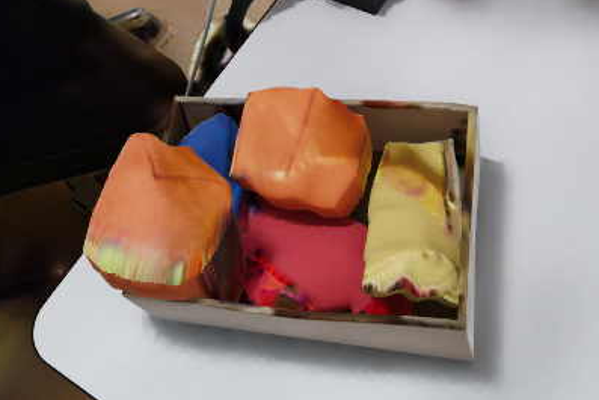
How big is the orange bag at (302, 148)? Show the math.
Physical size ≈ 9.4 cm
Edges: (237, 135), (371, 162)
Size in the image = √((371 - 237)² + (162 - 135)²) = 137 px
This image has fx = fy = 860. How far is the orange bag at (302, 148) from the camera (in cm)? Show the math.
Depth = focal length · physical size / size in the image = 860 · 9.4 / 137 = 59.0 cm
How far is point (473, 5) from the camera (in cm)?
66.8
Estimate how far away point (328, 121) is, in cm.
55.9
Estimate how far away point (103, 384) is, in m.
0.581
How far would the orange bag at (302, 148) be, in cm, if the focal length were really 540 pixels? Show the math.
Depth = focal length · physical size / size in the image = 540 · 9.4 / 137 = 37.1 cm
